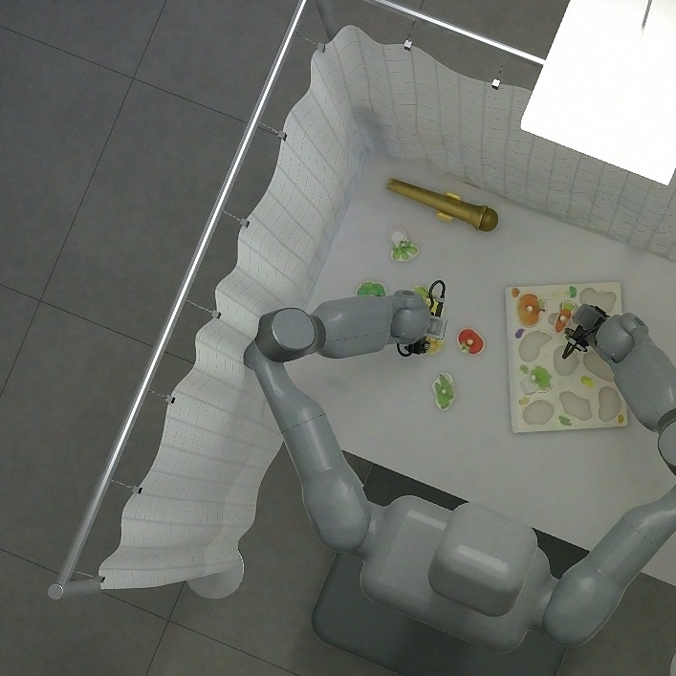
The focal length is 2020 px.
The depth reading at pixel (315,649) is 4.85 m.
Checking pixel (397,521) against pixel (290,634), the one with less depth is pixel (397,521).
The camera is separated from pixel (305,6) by 3.22 m.
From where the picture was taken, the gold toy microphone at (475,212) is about 4.12 m away.
